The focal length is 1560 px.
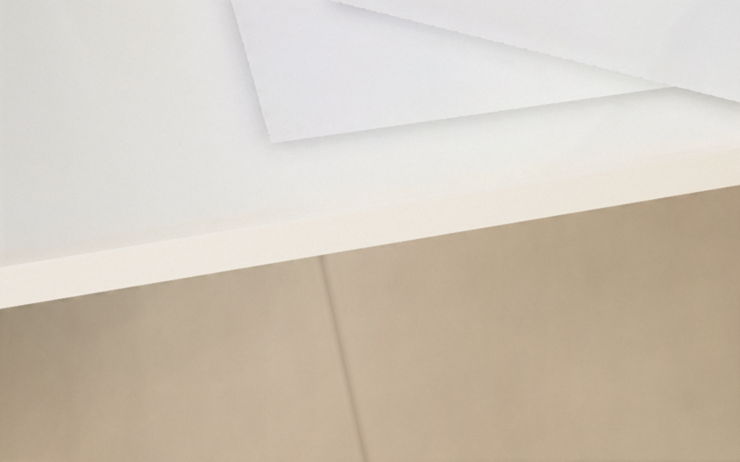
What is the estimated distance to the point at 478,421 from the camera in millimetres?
1140

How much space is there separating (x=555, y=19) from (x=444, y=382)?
2.763 ft

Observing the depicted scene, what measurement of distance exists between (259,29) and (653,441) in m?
0.899

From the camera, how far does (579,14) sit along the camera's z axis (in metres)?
0.319

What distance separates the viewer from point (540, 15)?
0.318 metres

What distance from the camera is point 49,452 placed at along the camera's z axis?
108.8cm

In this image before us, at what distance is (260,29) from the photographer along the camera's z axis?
0.310 metres

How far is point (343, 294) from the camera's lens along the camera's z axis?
1154mm

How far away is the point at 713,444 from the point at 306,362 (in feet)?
1.017

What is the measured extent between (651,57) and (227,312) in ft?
2.753

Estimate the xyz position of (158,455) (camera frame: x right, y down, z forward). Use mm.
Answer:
(-149, 158, 1099)

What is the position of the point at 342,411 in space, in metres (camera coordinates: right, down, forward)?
(-0.020, 0.130, 1.128)

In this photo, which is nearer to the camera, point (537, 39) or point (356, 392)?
point (537, 39)

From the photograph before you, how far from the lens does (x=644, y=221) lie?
1207 millimetres

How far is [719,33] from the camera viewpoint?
0.323m

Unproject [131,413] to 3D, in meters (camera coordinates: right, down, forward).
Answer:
(-0.169, 0.129, 1.105)

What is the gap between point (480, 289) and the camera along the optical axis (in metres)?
1.171

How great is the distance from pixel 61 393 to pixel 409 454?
25.2 cm

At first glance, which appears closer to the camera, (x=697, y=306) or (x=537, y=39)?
(x=537, y=39)

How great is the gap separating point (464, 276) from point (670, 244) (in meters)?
0.167
